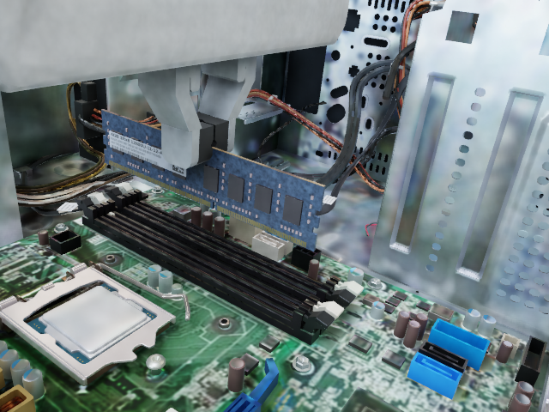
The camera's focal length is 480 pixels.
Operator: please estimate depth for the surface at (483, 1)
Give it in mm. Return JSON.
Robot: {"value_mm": 205}
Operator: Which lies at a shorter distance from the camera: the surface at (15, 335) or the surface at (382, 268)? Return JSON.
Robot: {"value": "surface at (15, 335)"}
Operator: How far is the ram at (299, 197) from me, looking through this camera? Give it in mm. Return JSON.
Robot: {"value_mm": 197}
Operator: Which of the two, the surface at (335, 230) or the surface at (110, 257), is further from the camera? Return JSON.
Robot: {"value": "surface at (335, 230)"}
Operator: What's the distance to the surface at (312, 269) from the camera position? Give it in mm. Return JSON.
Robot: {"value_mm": 241}
